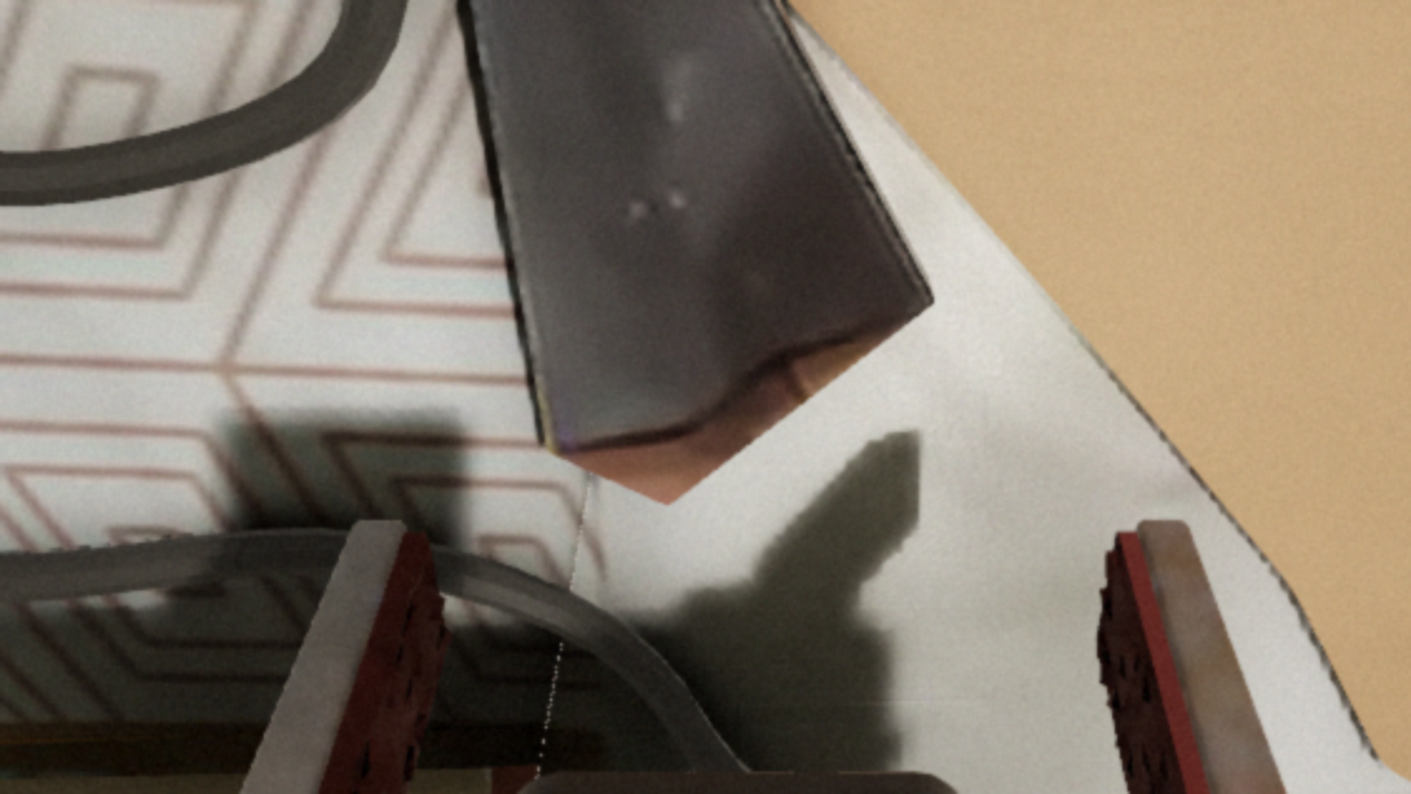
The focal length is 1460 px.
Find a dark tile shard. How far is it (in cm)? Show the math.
Position in the image: (638, 134)
Endpoints: (514, 261), (885, 198)
Apparent size = sqrt((885 - 514)**2 + (261 - 198)**2) = 376 px
True size ~ 4.7 cm
Distance = focal length * true size / apparent size = 1460 * 4.7 / 376 = 18.2 cm
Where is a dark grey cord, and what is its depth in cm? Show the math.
Position in the image: (350, 74)
Endpoints: (18, 205), (398, 39)
Apparent size = sqrt((398 - 18)**2 + (205 - 39)**2) = 415 px
True size ~ 4.9 cm
Distance = focal length * true size / apparent size = 1460 * 4.9 / 415 = 17.2 cm
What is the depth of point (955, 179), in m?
0.185
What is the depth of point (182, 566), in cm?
20.4
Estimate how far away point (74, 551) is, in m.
0.206
